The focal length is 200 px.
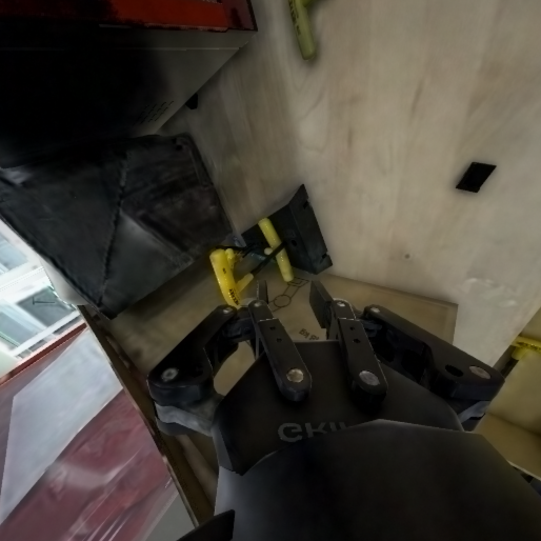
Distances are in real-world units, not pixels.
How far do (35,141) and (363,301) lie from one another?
507mm

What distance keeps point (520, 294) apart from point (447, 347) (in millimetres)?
254

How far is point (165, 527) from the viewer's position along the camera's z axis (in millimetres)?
629

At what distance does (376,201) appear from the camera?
0.908 ft

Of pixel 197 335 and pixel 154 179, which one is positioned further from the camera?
pixel 154 179

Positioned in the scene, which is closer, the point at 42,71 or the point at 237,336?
the point at 237,336

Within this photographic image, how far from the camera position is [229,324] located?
0.373ft

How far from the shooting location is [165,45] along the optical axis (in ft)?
0.567

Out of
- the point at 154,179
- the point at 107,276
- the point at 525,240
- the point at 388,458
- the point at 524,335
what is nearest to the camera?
the point at 388,458

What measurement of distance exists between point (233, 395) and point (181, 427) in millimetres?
29

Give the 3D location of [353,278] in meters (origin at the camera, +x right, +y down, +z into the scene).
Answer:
(0.142, 0.015, 0.375)

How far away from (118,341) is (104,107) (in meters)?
0.365

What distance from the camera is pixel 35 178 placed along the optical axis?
268mm

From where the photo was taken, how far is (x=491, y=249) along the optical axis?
241mm

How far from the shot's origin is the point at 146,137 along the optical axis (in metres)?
0.371

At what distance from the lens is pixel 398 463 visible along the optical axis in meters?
0.035

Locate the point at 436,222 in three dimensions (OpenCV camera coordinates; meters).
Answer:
(0.192, -0.056, 0.254)
